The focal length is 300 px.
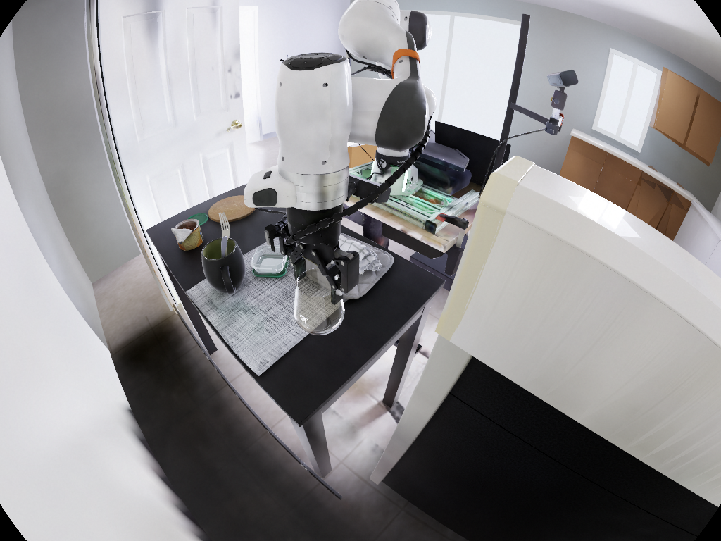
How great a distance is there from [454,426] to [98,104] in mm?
1572

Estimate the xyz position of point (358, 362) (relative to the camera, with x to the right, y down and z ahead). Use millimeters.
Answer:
(-3, 179, 559)

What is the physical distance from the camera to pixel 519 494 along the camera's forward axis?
1.238ft

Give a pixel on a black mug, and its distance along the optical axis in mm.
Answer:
(233, 270), 630 mm

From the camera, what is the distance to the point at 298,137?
28.1 cm

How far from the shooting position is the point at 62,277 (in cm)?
96.8

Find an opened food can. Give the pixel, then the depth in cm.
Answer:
[188,244], 78.0 cm

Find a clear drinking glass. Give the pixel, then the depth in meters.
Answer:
(313, 306), 0.457 meters

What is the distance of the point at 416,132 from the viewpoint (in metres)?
0.340

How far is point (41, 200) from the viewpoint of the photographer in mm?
939

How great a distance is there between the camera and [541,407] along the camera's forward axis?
27.0 cm

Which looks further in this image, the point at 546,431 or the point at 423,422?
the point at 423,422

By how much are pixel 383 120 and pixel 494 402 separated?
14.79 inches

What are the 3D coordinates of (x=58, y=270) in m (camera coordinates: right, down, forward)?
(-1.523, 0.002, 0.933)

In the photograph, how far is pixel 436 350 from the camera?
0.321 meters

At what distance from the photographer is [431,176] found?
112.0cm

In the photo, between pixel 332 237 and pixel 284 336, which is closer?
pixel 332 237

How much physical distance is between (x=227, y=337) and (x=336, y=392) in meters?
0.260

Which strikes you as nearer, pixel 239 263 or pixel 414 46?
pixel 414 46

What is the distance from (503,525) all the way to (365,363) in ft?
1.899
